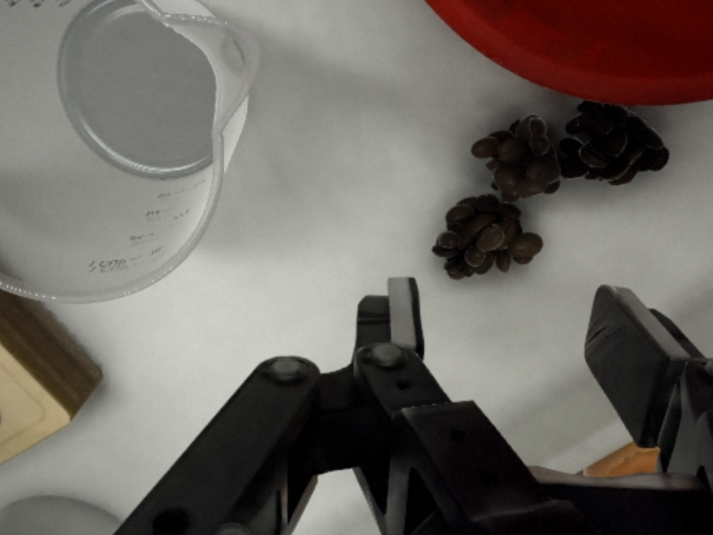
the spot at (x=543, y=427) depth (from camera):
0.268 m.
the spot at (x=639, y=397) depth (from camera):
0.137 m.
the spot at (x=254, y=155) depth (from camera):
0.237 m.
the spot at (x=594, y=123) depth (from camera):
0.207 m.
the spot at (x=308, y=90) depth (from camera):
0.228 m.
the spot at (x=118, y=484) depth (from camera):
0.301 m.
